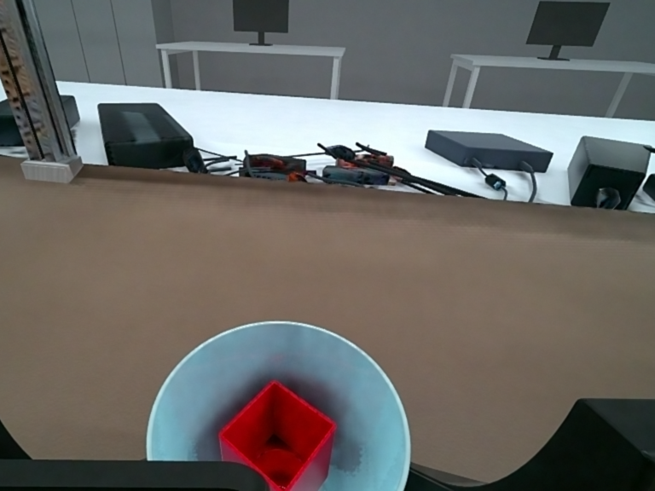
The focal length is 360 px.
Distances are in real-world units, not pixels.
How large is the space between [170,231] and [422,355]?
0.839 ft

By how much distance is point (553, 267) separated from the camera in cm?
35.4

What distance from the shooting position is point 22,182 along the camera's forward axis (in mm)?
416

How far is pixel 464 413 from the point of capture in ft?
0.691

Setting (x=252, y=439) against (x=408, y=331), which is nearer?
(x=252, y=439)

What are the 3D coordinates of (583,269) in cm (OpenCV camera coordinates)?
(22.7, 2.2, 35.5)

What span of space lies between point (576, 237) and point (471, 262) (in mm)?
142

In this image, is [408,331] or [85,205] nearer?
[408,331]

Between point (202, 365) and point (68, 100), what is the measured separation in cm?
78.8

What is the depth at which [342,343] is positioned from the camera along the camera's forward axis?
5.39 inches

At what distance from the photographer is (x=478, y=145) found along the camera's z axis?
0.638 meters

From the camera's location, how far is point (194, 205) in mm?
401

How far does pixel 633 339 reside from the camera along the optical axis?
0.918 feet

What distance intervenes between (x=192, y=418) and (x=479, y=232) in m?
0.351

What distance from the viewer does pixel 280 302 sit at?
274 millimetres

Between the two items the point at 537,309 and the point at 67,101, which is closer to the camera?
the point at 537,309

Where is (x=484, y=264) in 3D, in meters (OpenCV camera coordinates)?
(0.140, 0.018, 0.348)
